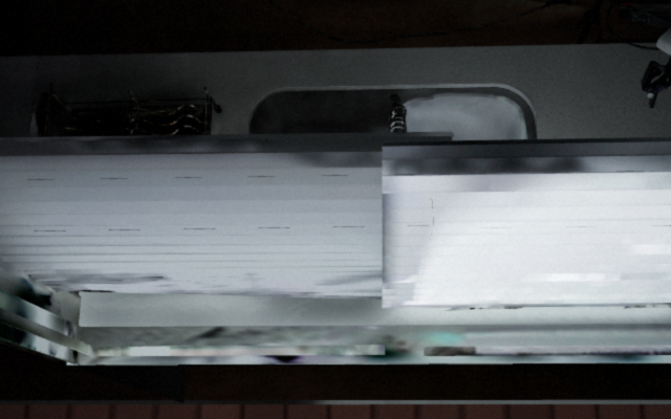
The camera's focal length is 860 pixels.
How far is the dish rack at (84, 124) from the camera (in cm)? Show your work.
Physical span ≈ 42.9 cm
Edges: (31, 109), (222, 109)
Apparent span = 222 − 31 = 191 px
Distance from the camera = focal length × physical span / apparent span = 860 × 42.9 / 191 = 193.2 cm
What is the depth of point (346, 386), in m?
2.77
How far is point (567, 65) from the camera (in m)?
2.07
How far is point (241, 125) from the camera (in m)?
2.07
